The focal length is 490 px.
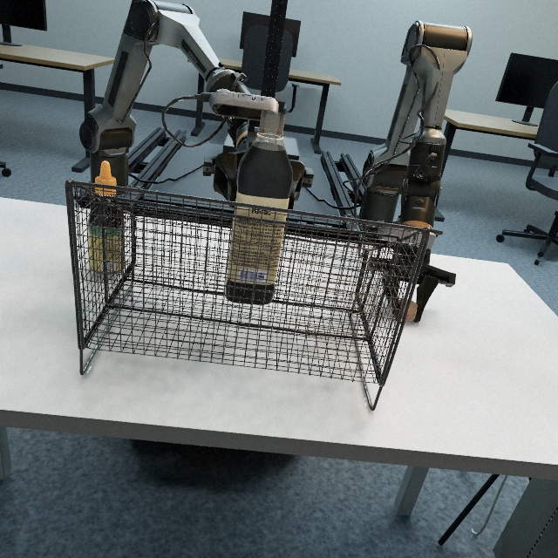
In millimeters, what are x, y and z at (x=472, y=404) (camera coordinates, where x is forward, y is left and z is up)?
(640, -250, -162)

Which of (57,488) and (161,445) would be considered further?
(161,445)

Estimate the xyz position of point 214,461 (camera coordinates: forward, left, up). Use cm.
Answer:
(143.9, 18.6, -53.1)

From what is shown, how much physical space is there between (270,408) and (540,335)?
0.517 meters

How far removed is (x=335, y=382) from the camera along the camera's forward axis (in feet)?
2.095

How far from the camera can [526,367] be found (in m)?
0.735

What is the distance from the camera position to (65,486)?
4.251ft

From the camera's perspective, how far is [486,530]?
53.71 inches

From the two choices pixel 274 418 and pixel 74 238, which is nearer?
pixel 74 238

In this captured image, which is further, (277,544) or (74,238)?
(277,544)

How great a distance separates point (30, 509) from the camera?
1.226m

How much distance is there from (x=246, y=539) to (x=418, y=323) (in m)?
0.787

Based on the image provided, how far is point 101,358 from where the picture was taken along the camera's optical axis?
0.613 meters

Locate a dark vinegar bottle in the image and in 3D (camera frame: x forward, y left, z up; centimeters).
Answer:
(265,175), at (56.0, 1.5, 11.7)

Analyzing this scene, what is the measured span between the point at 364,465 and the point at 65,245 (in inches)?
43.26

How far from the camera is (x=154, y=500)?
4.256ft

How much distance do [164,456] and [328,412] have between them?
995 mm

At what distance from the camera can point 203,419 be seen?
1.793 ft

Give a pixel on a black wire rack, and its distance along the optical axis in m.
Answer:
(71, 215), 0.482 m
